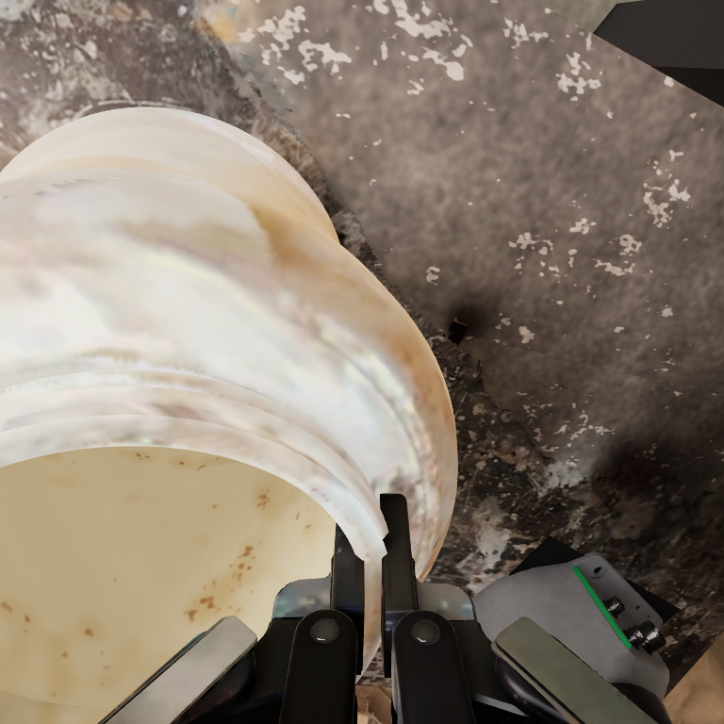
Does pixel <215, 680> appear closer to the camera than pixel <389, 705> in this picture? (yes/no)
Yes.
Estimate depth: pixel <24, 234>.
10.9 centimeters.
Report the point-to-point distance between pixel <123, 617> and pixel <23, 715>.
7.4 centimeters.
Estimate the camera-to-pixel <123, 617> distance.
22.1 centimeters.
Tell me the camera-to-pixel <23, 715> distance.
14.8 centimeters.
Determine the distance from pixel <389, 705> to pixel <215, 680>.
113.4 centimeters.
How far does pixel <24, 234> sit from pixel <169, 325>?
3.1 centimeters.
